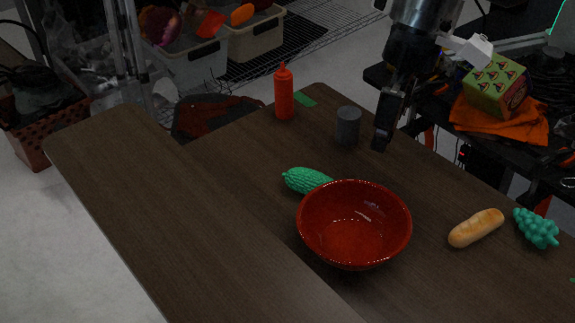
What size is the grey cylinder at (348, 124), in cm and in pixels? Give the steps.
Physical span ≈ 7.1 cm
Endpoints: (347, 146), (349, 105)
Span in the image = √((349 − 347)² + (146 − 105)²) = 41 px
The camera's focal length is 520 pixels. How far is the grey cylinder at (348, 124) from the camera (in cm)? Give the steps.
Distance from the camera = focal length × physical span / span in the image = 520 × 7.1 / 41 = 90.0 cm
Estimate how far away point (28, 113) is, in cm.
178.2
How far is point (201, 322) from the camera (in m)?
0.52
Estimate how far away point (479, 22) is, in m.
1.26
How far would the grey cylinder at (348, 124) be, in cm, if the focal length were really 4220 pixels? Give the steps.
Distance from the camera = focal length × physical span / span in the image = 4220 × 7.1 / 41 = 730.8 cm
